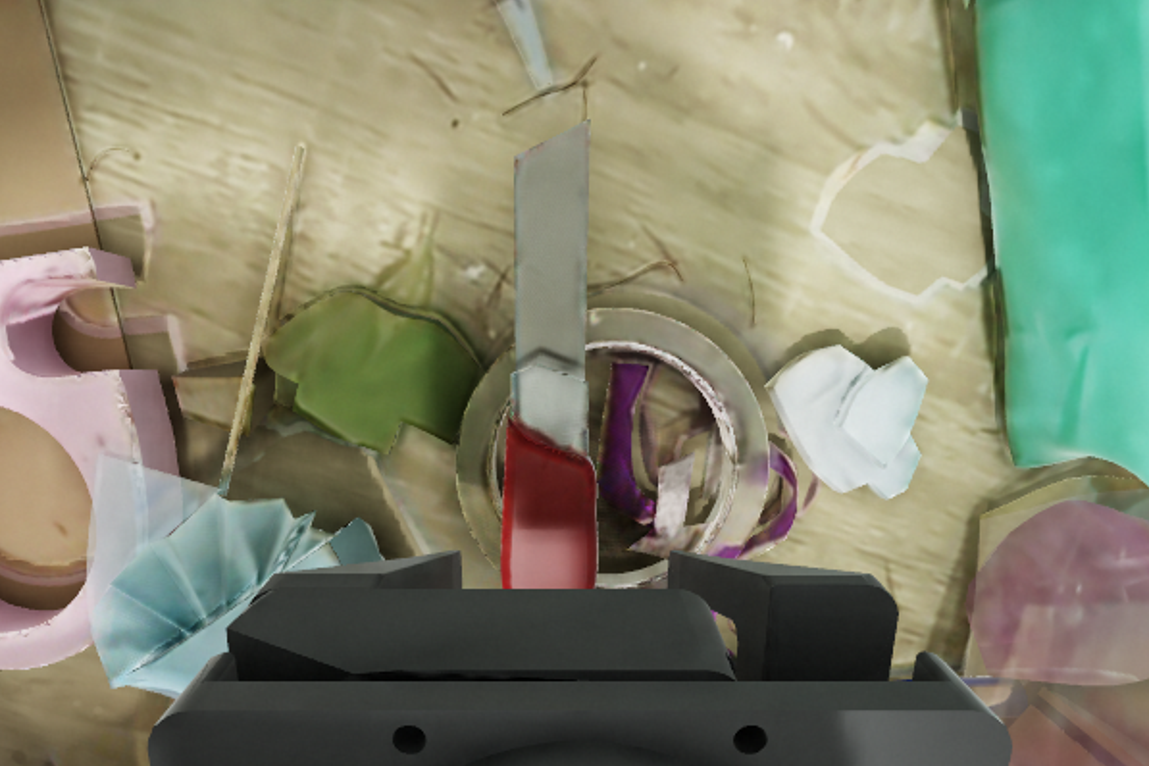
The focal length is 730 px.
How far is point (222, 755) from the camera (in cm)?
8.6
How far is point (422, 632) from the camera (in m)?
0.104
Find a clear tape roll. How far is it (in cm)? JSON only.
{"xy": [740, 505], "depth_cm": 22.6}
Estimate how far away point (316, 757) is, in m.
0.086
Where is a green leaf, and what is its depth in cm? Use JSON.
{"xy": [339, 362], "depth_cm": 22.2}
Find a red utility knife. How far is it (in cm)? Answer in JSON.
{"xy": [555, 522], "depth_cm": 20.2}
